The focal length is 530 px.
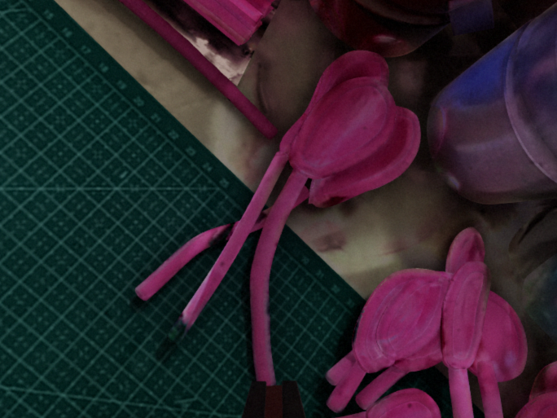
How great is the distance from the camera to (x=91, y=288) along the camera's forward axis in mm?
205

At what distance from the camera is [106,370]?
20.2 cm

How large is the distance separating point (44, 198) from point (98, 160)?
0.025m

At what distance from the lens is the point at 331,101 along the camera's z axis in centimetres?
24.3

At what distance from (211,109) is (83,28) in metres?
0.062

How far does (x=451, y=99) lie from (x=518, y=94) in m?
0.043

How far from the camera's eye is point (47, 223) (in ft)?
0.665

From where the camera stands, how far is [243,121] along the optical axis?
0.243 metres

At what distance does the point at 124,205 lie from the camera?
0.214m

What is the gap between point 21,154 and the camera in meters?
0.204

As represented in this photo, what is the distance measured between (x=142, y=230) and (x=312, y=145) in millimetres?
81

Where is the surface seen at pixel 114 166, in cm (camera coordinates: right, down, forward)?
(-6.7, -1.7, 21.6)

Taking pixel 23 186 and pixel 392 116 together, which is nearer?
pixel 23 186

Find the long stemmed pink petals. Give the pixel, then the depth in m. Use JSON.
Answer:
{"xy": [231, 233], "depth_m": 0.222}

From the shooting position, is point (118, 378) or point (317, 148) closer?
point (118, 378)

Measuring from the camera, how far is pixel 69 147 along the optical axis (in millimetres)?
210

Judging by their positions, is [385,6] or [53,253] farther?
[385,6]

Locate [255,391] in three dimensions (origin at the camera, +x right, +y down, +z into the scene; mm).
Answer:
(-7, 54, 157)

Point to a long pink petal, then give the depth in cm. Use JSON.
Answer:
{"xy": [359, 129], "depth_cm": 24.5}
